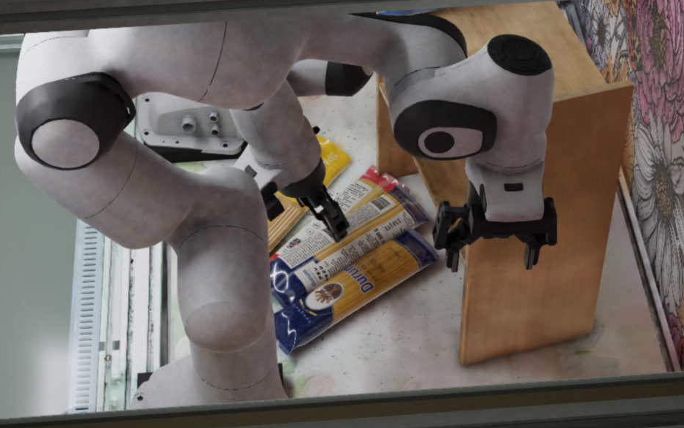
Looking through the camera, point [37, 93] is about 1.44 m away.
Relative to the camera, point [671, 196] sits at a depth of 2.09 m.
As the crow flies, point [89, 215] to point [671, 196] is 0.89 m.
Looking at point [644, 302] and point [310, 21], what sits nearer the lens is point [310, 21].
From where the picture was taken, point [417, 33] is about 1.62 m away.
